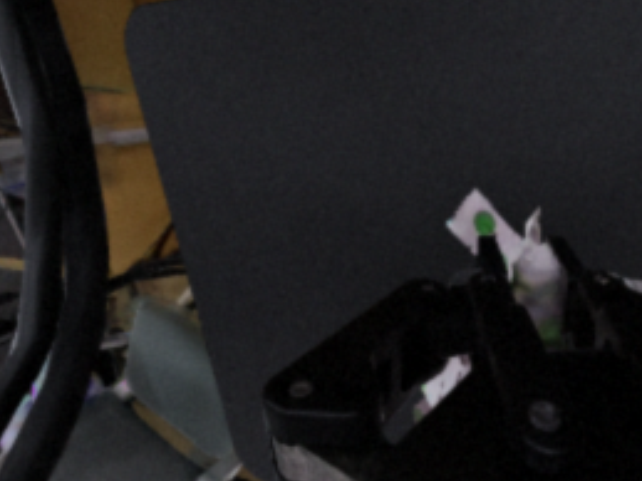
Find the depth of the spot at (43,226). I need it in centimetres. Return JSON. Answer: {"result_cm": 7.4}
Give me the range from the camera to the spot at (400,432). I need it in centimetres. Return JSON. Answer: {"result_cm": 51.6}
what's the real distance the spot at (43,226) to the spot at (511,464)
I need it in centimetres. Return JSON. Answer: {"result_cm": 7.9}
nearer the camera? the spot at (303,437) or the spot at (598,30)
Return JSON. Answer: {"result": "spot at (303,437)"}
